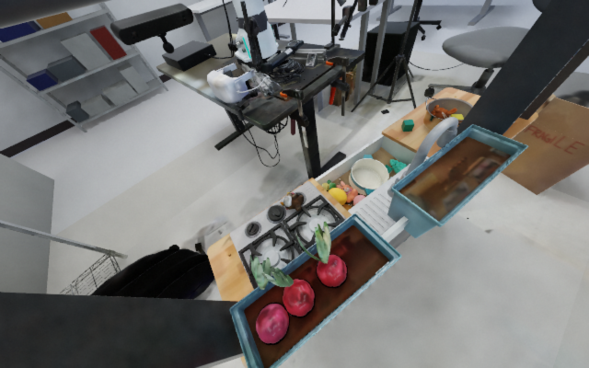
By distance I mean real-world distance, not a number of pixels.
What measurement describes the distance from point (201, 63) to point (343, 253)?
132.4 centimetres

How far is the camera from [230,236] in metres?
0.52

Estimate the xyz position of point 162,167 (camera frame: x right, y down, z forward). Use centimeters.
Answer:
(-125.3, -15.3, 171.7)

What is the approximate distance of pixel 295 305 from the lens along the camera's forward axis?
265 mm

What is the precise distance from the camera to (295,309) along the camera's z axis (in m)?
0.27

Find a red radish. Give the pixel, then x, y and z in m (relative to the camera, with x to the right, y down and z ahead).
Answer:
(295, 297), at (0.002, 0.170, 0.270)

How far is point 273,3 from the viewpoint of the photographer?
1695 mm

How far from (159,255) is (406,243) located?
4.519ft

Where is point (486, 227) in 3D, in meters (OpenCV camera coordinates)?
(0.998, 0.227, 0.942)

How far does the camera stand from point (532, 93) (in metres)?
0.33

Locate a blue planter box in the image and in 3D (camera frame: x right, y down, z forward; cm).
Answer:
[480,150], at (40.0, -7.2, 38.8)

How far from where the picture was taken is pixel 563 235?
34.01 inches

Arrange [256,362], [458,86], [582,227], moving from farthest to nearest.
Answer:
[458,86]
[582,227]
[256,362]

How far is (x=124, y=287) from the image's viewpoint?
0.93m

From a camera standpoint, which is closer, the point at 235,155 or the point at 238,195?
the point at 238,195

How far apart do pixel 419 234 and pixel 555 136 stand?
3.667 ft

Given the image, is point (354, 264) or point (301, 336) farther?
point (354, 264)

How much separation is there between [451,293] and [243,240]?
961 millimetres

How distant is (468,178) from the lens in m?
0.36
